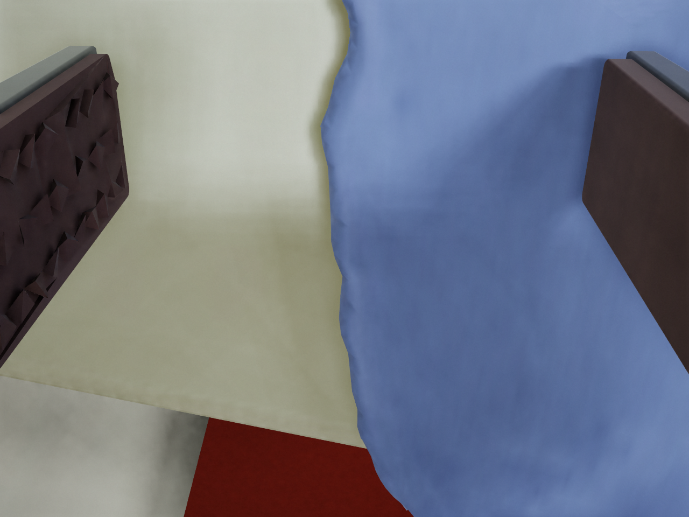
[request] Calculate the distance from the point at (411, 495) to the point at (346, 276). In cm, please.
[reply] 5.0 centimetres
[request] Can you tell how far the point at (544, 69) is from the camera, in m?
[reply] 0.101 metres
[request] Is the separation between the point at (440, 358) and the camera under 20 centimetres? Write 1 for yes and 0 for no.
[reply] 1
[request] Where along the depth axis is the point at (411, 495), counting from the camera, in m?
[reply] 0.143 metres
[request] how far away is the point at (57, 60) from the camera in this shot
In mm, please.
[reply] 86 millimetres
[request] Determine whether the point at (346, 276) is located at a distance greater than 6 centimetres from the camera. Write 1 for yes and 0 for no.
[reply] 1
